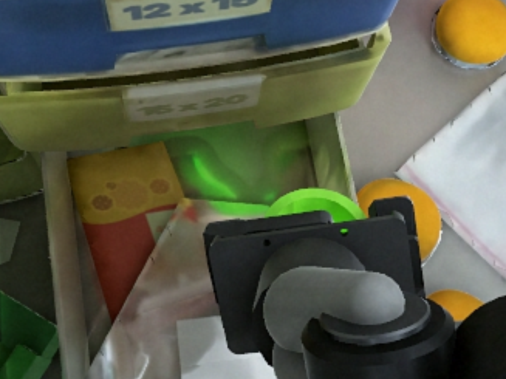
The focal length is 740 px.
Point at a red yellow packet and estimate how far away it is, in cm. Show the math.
Pixel: (121, 184)
Opposite edges: (88, 241), (170, 217)
Apparent size = √((170 - 88)² + (241 - 217)²) = 85 px
Actual size ≈ 6.8 cm
Depth = focal length · actual size / apparent size = 740 · 6.8 / 85 = 59.2 cm
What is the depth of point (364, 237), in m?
0.38
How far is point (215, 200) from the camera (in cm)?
61.6
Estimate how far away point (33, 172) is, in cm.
66.6
